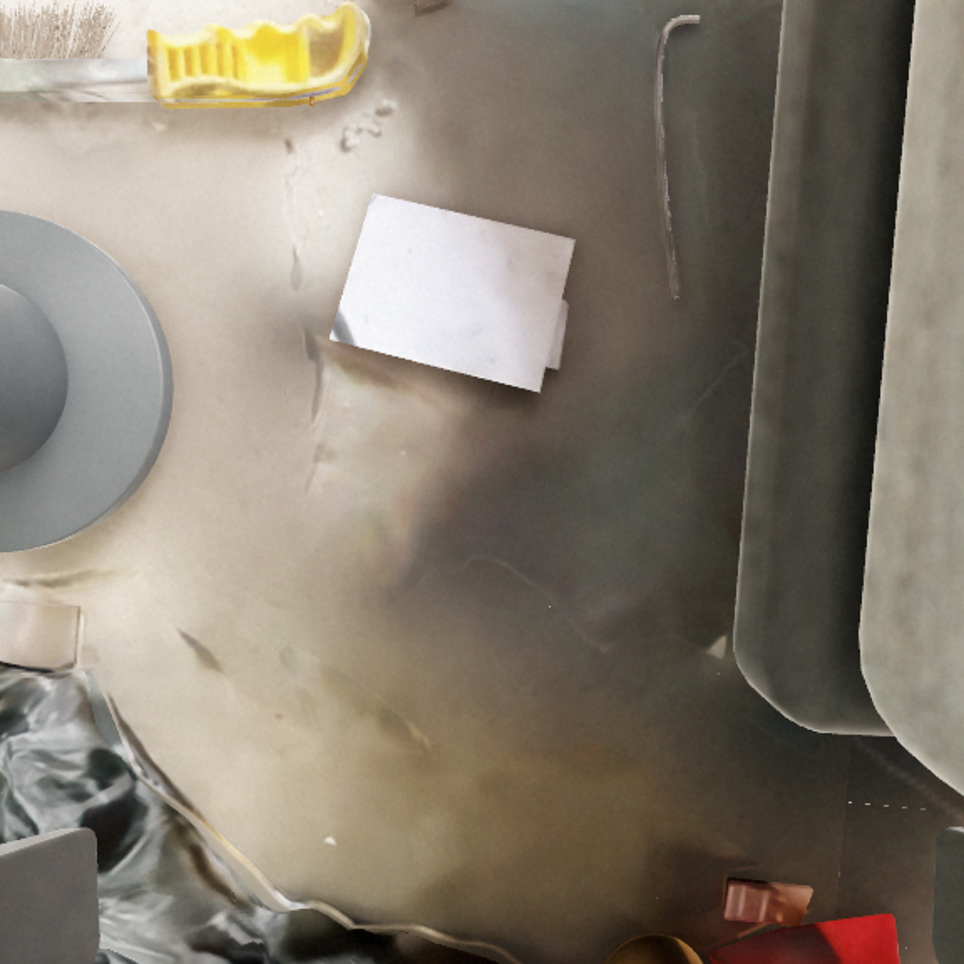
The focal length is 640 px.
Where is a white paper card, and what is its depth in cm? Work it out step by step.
Location: (449, 303)
Endpoints: (351, 264), (567, 318)
Apparent span = sqrt((567 - 351)**2 + (318 - 264)**2) = 223 px
True span ~ 10.6 cm
Distance from the camera = focal length * true span / apparent span = 640 * 10.6 / 223 = 30.4 cm
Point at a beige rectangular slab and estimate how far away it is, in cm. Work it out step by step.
Location: (52, 631)
Endpoints: (18, 664), (23, 601)
Apparent span = sqrt((23 - 18)**2 + (664 - 601)**2) = 63 px
True span ~ 3.1 cm
Distance from the camera = focal length * true span / apparent span = 640 * 3.1 / 63 = 31.5 cm
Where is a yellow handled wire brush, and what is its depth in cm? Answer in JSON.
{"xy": [285, 77], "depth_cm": 28.9}
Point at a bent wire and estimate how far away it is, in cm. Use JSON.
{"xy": [663, 179], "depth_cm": 31.0}
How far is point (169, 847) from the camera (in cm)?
29.5
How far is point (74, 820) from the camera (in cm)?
28.4
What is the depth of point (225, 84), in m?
0.289
